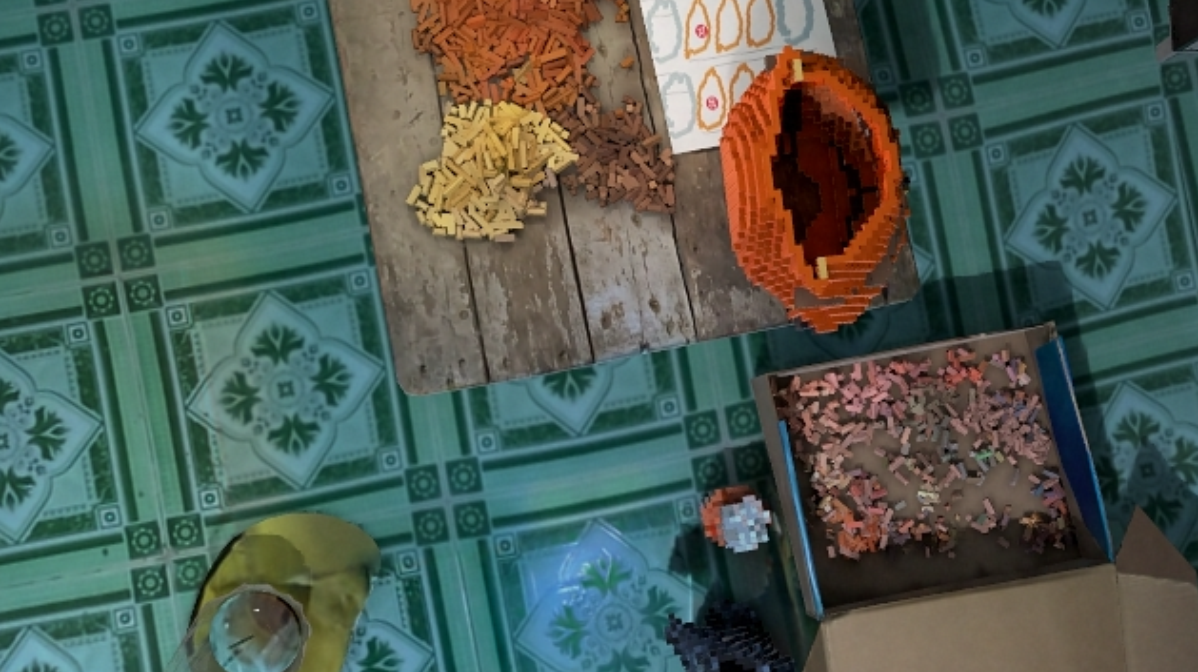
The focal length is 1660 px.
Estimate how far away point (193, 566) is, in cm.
181.2
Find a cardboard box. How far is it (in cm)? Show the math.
Position in the image: (939, 650)
Endpoints: (801, 593), (1169, 541)
Span in the image = sqrt((1169 - 801)^2 + (593 - 541)^2) = 372 px
True span ≈ 40.0 cm
Distance = focal length * true span / span in the image = 1660 * 40.0 / 372 = 178.5 cm
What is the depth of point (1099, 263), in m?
1.914
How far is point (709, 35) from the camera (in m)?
1.588
